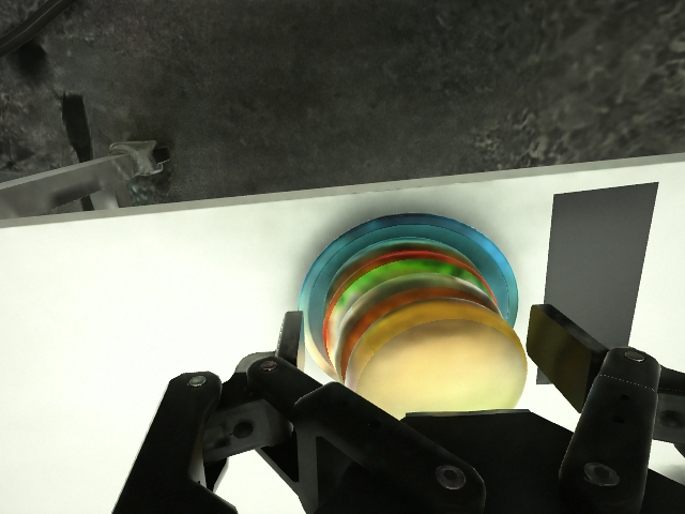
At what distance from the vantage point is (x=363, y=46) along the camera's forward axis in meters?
0.871

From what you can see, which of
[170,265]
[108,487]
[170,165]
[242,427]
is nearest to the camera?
[242,427]

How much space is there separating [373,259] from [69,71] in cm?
99.1

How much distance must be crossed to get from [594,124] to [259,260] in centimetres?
101.9

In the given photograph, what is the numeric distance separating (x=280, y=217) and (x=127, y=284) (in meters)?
0.081

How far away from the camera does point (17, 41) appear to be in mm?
812

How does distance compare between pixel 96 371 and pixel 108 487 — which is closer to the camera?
pixel 96 371

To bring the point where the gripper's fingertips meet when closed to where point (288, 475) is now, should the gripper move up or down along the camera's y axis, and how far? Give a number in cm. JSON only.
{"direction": "down", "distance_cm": 3.1}

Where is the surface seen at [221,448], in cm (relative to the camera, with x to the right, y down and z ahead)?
(-3.2, 5.0, 10.8)

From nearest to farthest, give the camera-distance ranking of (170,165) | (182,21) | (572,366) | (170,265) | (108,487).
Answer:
1. (572,366)
2. (170,265)
3. (108,487)
4. (182,21)
5. (170,165)

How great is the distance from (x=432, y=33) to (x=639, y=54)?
17.67 inches

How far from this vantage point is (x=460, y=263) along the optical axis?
16.5cm

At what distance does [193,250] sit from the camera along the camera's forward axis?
7.49 inches

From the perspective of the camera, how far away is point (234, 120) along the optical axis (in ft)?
2.993

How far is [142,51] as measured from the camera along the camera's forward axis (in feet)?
2.801

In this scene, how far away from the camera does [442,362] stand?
0.448 ft

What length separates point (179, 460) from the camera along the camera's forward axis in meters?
0.080

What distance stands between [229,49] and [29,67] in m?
0.426

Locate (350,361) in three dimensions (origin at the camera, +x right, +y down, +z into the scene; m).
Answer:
(0.003, 0.036, 0.142)

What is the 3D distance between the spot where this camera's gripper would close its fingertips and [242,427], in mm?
87

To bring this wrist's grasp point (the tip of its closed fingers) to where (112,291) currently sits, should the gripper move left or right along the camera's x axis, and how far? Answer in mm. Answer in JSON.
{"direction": "left", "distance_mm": 139}

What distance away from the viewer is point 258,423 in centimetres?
11.0

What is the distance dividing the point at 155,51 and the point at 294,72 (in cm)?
29.3

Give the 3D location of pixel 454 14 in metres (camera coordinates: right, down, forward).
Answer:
(0.229, -0.499, 0.858)

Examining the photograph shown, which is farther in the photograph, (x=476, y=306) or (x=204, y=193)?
(x=204, y=193)

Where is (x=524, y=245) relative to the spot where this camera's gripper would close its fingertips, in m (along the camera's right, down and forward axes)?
(0.058, -0.030, 0.025)

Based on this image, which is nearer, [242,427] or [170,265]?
[242,427]
